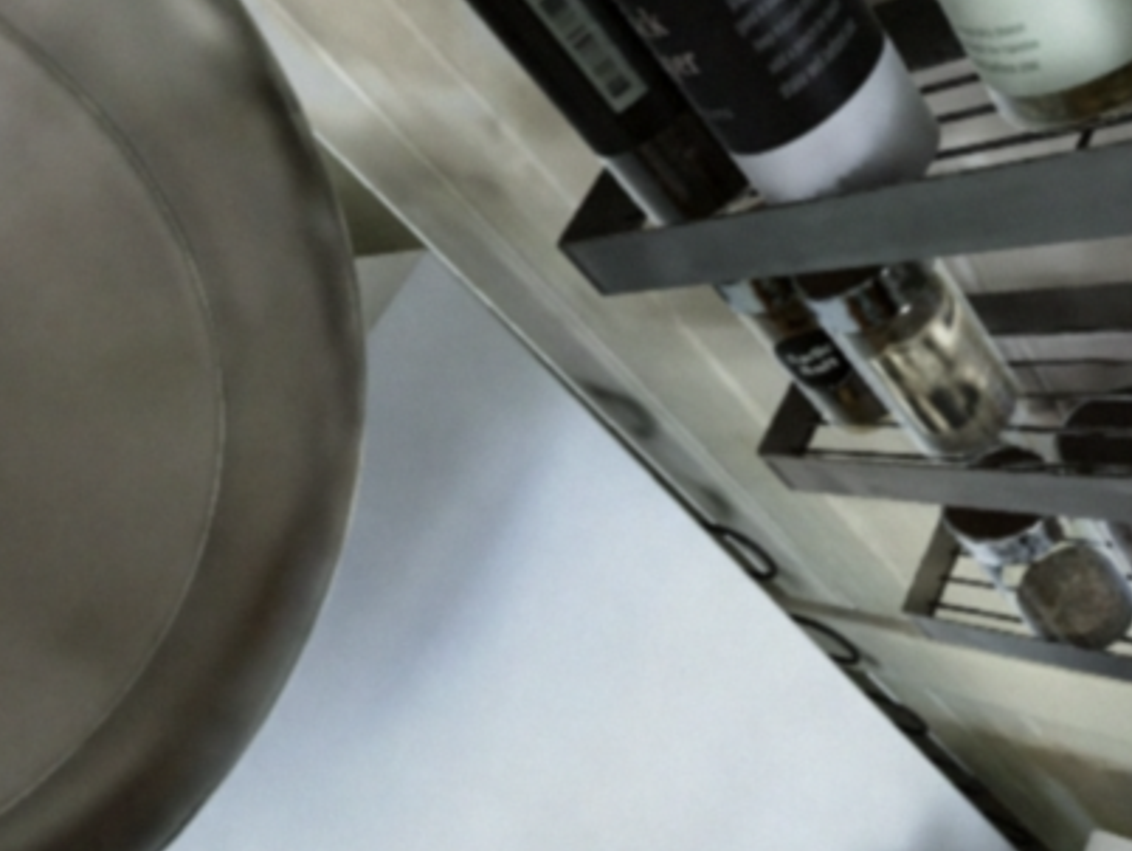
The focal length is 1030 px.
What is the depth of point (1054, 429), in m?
0.347
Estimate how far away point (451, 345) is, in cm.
46.4
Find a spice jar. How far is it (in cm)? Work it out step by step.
Position in the image: (956, 404)
Endpoints: (868, 383), (968, 303)
Size in the image = sqrt((968 - 868)^2 + (383 - 303)^2) = 128 px
Real size: about 3.9 cm
Distance from the camera = focal length * real size / size in the image = 1030 * 3.9 / 128 = 31.4 cm
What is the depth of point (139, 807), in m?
0.201
